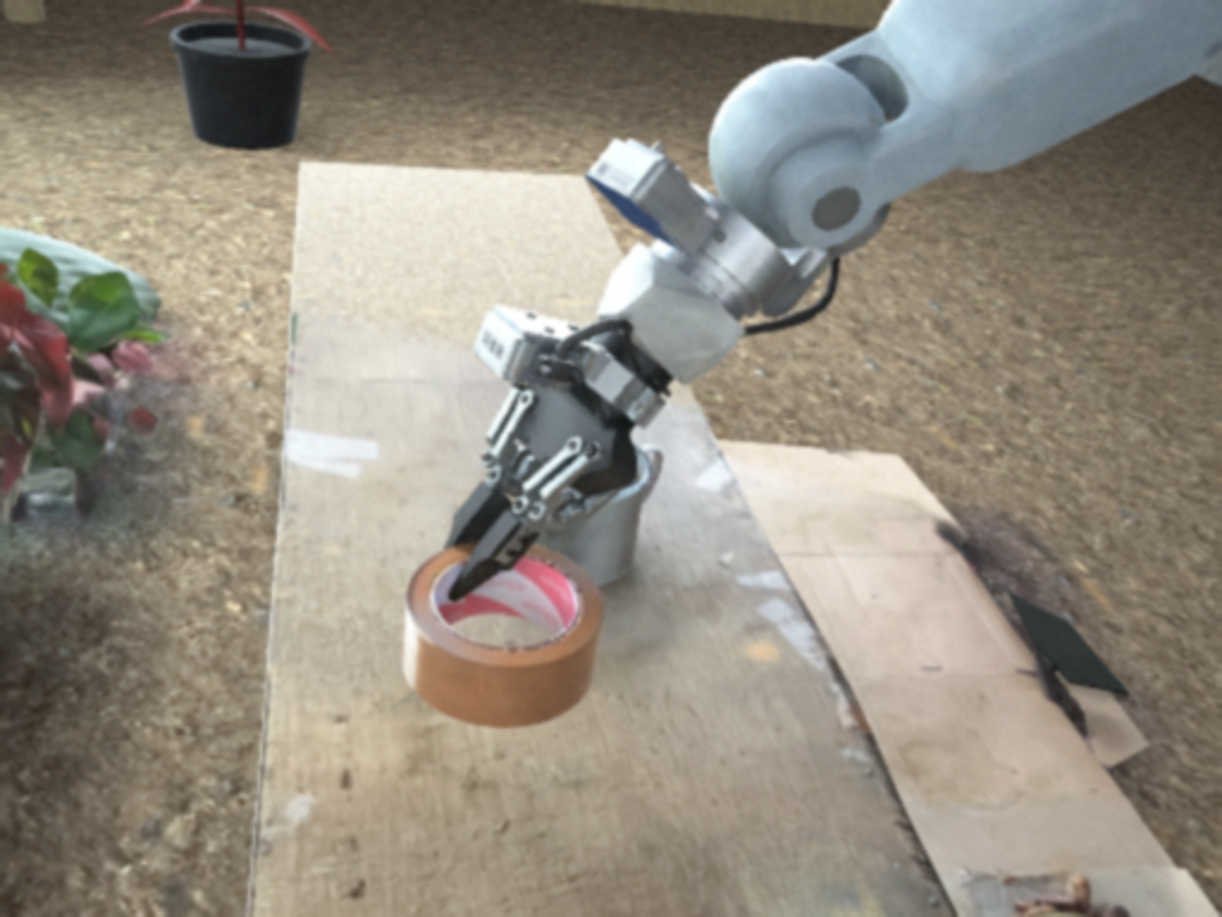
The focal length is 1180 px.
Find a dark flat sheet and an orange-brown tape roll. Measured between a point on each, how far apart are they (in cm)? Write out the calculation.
Dark flat sheet: at (1063, 655), depth ≈ 125.5 cm
Orange-brown tape roll: at (557, 595), depth ≈ 64.9 cm
Gap across the image ≈ 53.0 cm
Depth gap = 125.5 - 64.9 = 60.6 cm
Total distance = √(gap across the image² + depth gap²) = √(53.0² + 60.6²) = 80.5 cm
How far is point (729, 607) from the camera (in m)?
0.818
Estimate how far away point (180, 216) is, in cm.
200.5
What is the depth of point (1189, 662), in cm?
128.2
